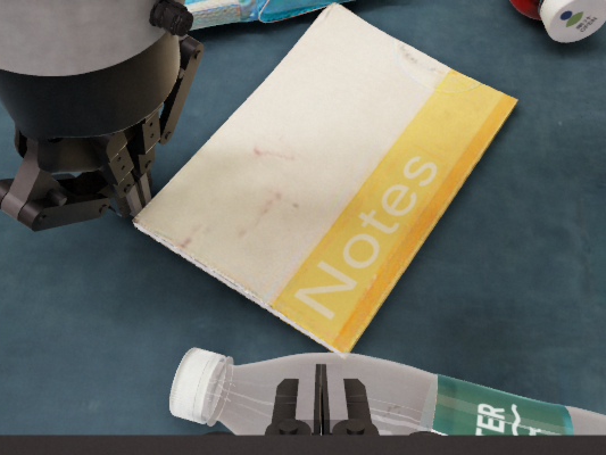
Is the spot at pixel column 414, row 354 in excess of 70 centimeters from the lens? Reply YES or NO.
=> NO.
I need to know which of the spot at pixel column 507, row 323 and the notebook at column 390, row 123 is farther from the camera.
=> The notebook at column 390, row 123.
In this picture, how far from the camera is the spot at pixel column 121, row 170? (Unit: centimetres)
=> Approximately 30.6 centimeters.
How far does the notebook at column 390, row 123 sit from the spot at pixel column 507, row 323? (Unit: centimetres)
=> Approximately 14.3 centimeters.
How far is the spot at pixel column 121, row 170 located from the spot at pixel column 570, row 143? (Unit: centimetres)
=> Approximately 27.4 centimeters.
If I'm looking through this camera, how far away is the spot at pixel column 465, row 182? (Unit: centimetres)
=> Approximately 38.7 centimeters.
